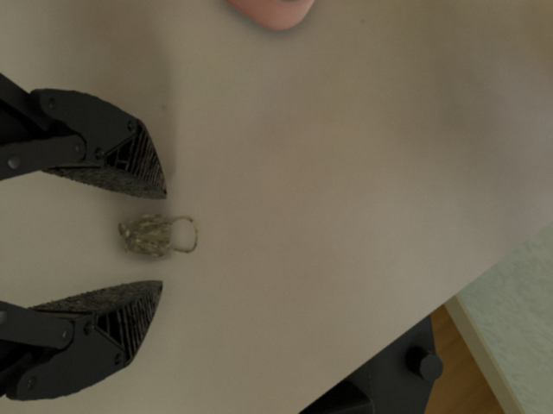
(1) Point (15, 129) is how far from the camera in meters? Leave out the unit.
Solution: 0.104
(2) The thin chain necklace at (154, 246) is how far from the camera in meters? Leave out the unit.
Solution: 0.204
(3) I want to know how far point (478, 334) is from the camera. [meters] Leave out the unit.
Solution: 1.007
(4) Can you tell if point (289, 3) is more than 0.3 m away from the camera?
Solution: no
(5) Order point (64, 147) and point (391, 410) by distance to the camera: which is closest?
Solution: point (64, 147)
